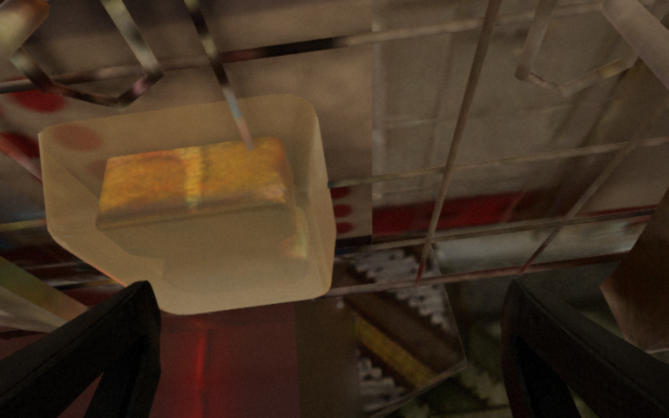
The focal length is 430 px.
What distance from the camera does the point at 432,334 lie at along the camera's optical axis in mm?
256

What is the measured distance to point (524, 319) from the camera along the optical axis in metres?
0.088

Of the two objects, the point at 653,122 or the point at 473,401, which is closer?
the point at 653,122

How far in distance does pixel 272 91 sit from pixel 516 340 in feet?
0.251

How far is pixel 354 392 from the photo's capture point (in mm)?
257

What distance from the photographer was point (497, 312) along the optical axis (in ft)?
0.962

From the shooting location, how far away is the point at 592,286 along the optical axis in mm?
296

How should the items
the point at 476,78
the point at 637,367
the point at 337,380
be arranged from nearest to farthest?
the point at 637,367, the point at 476,78, the point at 337,380

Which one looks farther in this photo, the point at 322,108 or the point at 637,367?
the point at 322,108

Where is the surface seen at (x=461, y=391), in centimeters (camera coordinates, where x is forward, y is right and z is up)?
(27.3, 8.1, -11.7)

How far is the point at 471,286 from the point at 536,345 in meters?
0.230

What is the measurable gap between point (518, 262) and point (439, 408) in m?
0.117

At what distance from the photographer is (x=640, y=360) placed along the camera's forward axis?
6.4 cm

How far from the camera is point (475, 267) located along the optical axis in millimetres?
308

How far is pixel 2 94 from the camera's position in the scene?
0.081 m

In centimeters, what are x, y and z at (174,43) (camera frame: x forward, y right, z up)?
(7.5, -2.8, 2.9)
